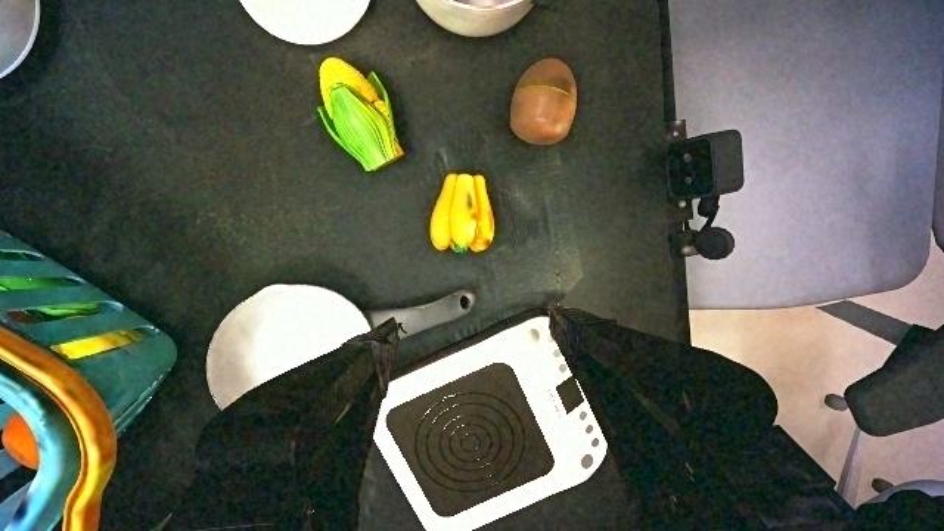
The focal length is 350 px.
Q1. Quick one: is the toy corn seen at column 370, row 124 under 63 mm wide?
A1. yes

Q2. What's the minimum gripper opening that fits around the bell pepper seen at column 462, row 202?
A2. The real width of the bell pepper seen at column 462, row 202 is roughly 44 mm.

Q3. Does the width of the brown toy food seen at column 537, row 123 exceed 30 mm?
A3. yes

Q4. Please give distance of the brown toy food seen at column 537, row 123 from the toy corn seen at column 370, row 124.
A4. The segment joining the brown toy food seen at column 537, row 123 and the toy corn seen at column 370, row 124 has a length of 115 mm.

